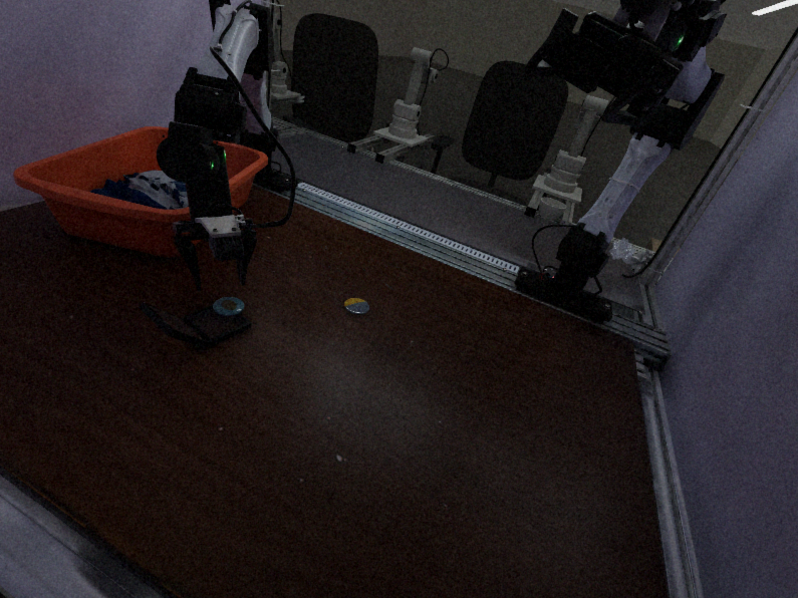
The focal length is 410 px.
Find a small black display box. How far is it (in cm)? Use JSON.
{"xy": [217, 331], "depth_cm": 57.6}
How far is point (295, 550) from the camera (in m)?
0.381
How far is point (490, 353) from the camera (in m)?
0.682
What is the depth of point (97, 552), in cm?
35.7
